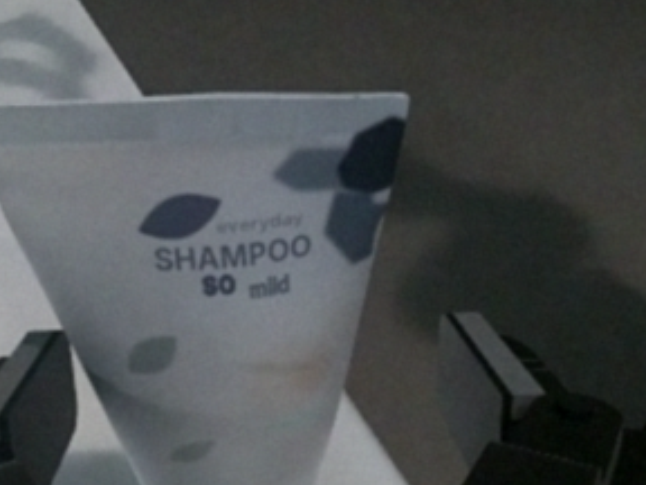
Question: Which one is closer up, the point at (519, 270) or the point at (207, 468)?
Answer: The point at (207, 468).

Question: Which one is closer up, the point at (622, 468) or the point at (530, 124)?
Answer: The point at (622, 468).

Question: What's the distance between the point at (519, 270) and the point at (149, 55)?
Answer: Around 1.01 m.

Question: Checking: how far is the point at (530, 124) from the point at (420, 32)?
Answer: Around 0.42 m.

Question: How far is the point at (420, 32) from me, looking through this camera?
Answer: Around 1.89 m.

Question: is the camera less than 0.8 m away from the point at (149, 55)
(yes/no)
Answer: No.

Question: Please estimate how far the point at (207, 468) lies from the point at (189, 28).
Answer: Around 1.85 m.

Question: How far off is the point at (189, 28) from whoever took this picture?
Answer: Around 1.86 m.

